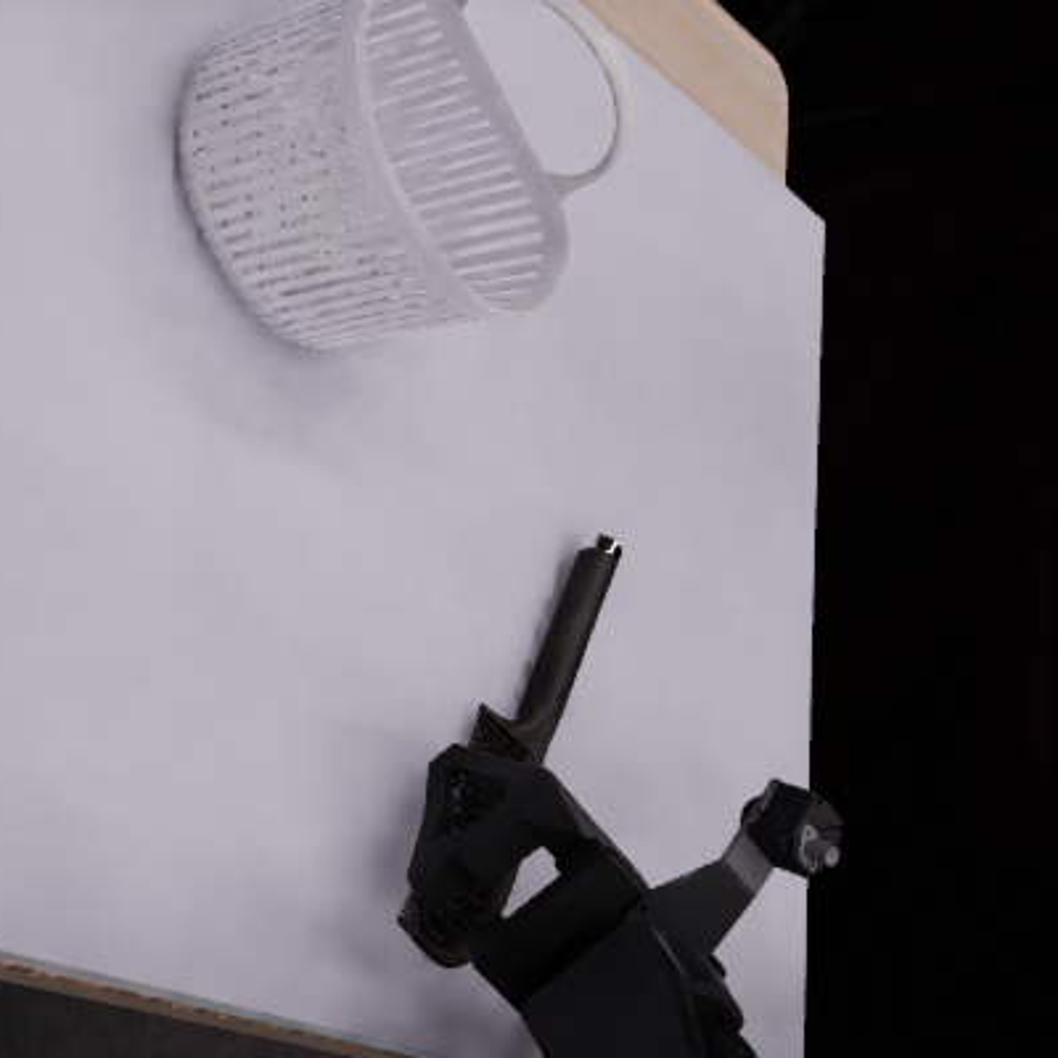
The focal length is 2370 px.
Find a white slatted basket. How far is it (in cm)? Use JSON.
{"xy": [242, 257], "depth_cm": 88.1}
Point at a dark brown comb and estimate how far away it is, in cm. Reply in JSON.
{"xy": [596, 583], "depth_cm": 103.6}
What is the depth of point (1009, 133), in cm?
225.1
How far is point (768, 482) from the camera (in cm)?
122.2
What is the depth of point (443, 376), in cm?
100.0
